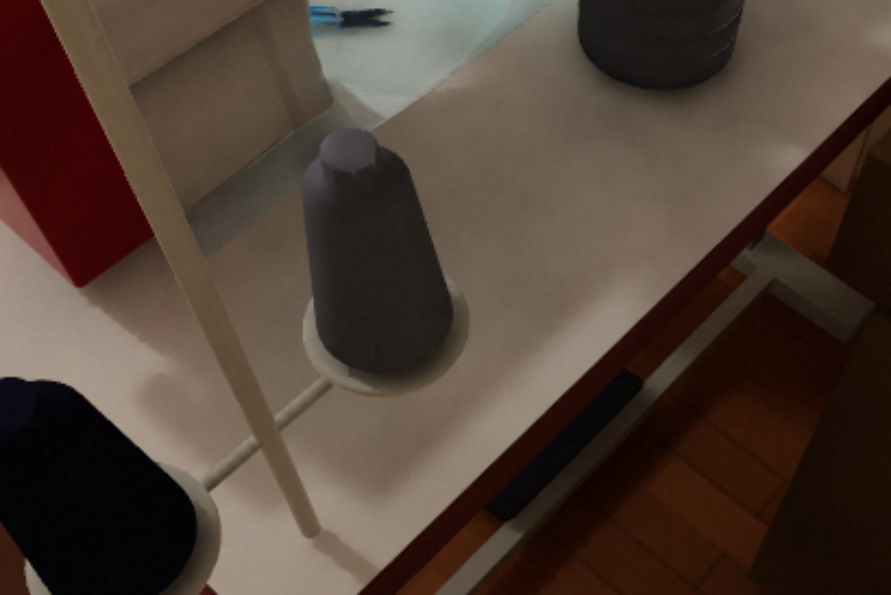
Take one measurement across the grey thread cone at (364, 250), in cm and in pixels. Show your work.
Actual span ≈ 5.4 cm
Edges: (309, 256), (433, 243)
Span in pixels = √((433 - 309)² + (256 - 243)²) = 125 px
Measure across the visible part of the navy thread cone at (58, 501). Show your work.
Actual span ≈ 5.7 cm
Edges: (16, 544), (126, 434)
Span in pixels = √((126 - 16)² + (544 - 434)²) = 156 px
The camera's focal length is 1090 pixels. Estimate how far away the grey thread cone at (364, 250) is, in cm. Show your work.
Depth = focal length × actual span / span in pixels = 1090 × 5.4 / 125 = 47.1 cm
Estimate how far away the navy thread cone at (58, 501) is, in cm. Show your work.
Depth = focal length × actual span / span in pixels = 1090 × 5.7 / 156 = 39.8 cm
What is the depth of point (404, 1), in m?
0.854
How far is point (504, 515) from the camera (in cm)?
138.5
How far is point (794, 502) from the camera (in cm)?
121.7
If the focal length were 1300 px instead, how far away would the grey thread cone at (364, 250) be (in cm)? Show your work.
Depth = focal length × actual span / span in pixels = 1300 × 5.4 / 125 = 56.2 cm
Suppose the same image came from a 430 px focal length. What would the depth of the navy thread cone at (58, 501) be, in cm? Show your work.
Depth = focal length × actual span / span in pixels = 430 × 5.7 / 156 = 15.7 cm
